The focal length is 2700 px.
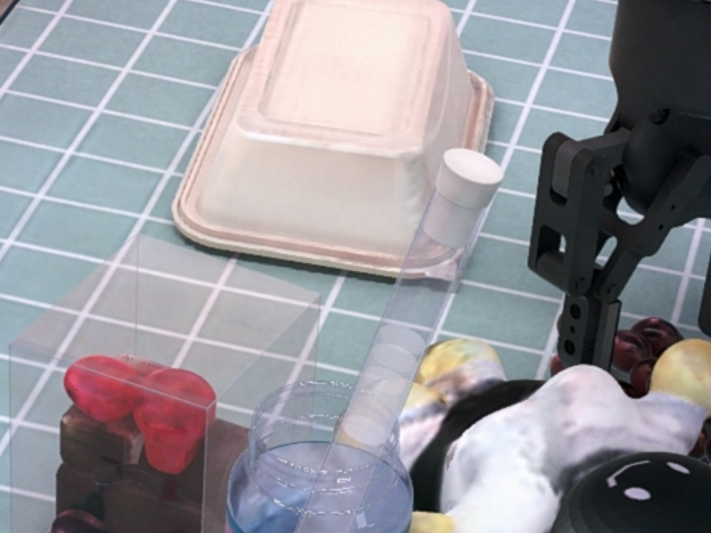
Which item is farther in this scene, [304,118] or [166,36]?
[166,36]

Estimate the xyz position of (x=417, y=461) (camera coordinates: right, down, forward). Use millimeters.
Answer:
(24, 74, 1023)

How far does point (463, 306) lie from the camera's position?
1166 mm

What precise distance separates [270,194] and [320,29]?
0.105 m

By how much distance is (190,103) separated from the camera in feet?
4.224

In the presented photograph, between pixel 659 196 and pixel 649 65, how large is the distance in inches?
2.12

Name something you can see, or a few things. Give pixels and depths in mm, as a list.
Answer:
- beige plastic food box (351, 65): 1220 mm
- clear stoppered test tube (445, 254): 881 mm

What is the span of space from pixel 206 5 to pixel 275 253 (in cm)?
22.9

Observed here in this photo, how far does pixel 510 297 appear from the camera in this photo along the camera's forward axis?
117.4cm

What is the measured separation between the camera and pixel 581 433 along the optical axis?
0.998 metres

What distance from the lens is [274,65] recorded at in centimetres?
121.5

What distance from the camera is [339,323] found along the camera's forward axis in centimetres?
114.9

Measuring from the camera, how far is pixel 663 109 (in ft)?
3.357

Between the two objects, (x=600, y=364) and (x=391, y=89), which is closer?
(x=600, y=364)

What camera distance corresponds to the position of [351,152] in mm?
1162

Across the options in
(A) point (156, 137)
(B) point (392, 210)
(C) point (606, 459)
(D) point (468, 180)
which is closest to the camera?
(D) point (468, 180)

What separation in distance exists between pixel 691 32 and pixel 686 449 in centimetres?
15.7

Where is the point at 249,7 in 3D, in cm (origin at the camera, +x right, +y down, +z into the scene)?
(-5.4, -13.1, 136.6)
